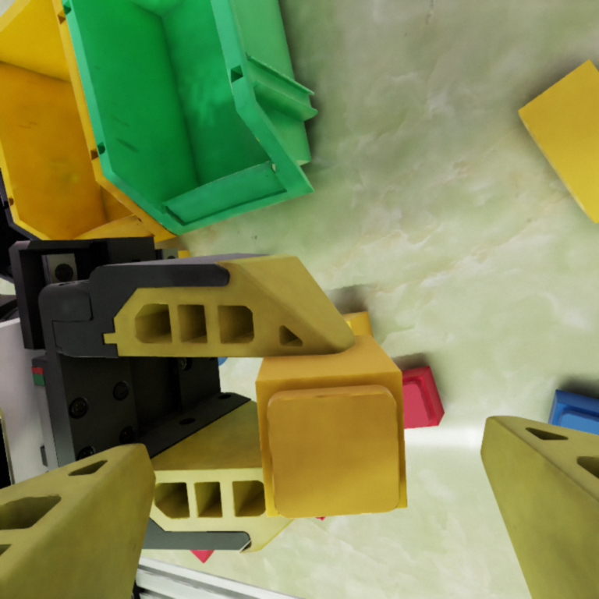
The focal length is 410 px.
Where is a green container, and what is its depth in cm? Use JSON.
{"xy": [168, 112], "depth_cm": 30.7}
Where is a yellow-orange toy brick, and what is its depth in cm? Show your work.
Position in the image: (312, 411)
Endpoints: (327, 354), (337, 515)
Apparent span = √((337 − 327)² + (515 − 354)²) = 161 px
Actual span ≈ 3.5 cm
Distance = focal length × actual span ÷ apparent span = 410 × 3.5 ÷ 161 = 8.9 cm
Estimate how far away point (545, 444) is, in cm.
7.5
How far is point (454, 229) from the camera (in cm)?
23.8
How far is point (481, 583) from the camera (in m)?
0.265
